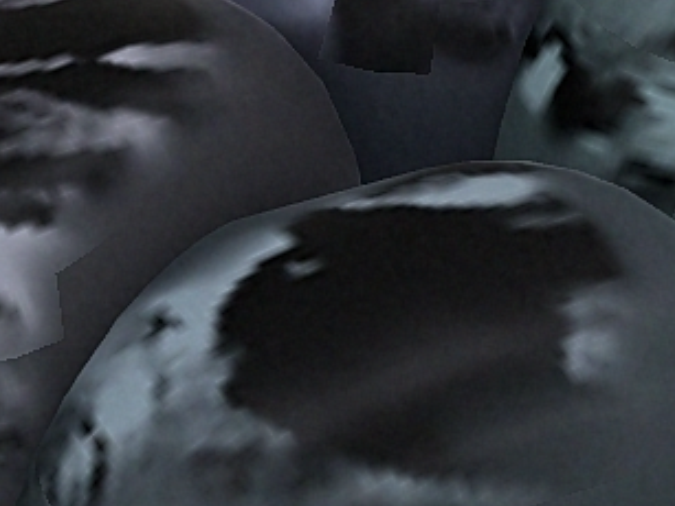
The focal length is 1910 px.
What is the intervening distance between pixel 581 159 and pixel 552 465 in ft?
0.436

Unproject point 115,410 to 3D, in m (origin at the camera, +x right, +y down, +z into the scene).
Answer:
(-0.059, 0.042, 0.509)

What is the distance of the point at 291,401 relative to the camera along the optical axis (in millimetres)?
498

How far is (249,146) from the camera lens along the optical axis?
0.561 meters

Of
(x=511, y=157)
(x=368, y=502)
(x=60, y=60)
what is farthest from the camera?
(x=511, y=157)

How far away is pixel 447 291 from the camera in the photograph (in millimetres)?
522

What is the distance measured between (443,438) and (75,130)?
13.6cm

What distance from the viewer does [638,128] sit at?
1.934 ft

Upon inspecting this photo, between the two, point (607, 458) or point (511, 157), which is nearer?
point (607, 458)

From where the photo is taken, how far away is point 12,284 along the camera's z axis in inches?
20.19

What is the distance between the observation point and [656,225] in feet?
1.840

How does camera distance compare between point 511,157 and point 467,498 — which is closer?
point 467,498

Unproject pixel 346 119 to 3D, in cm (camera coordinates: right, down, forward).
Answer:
(0.3, -4.3, 62.3)

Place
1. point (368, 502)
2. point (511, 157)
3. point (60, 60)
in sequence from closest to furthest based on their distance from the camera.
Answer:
point (368, 502)
point (60, 60)
point (511, 157)

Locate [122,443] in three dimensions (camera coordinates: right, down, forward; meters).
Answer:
(-0.057, 0.050, 0.504)

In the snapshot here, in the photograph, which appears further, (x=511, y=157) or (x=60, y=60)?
(x=511, y=157)

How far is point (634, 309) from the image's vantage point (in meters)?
0.525

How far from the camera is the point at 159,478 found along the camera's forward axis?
19.48 inches

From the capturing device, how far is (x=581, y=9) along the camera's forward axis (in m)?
0.601

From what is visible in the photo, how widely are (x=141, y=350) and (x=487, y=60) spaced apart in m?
0.164

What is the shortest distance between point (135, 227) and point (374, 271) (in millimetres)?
68

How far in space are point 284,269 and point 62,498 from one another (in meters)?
0.087

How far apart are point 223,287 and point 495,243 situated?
0.251 feet
